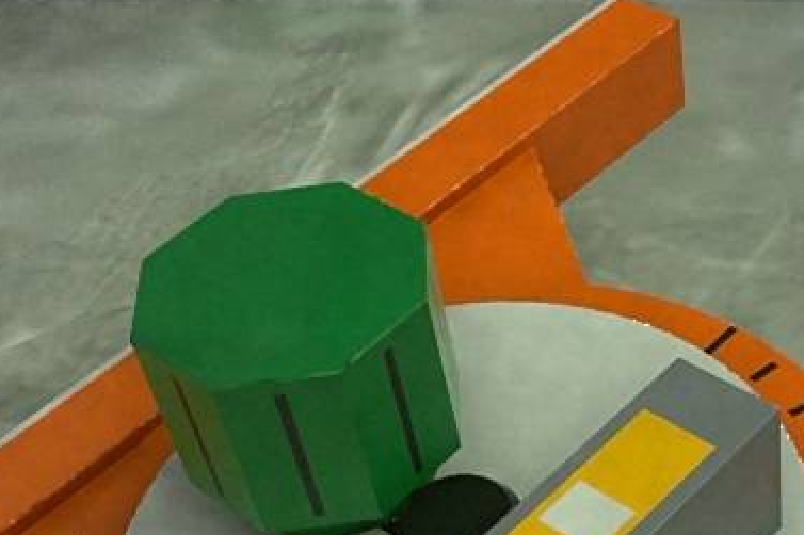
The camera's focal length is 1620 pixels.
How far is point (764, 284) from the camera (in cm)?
27.4
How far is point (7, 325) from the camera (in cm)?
28.7
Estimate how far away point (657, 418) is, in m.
0.160
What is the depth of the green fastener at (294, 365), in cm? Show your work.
Actual size ≈ 3.1 cm
Opposite edges: (153, 397), (449, 331)
Size in the image = √((449 − 153)² + (397 − 331)²) = 303 px
Distance from the camera = focal length × actual size ÷ size in the image = 1620 × 3.1 ÷ 303 = 16.6 cm
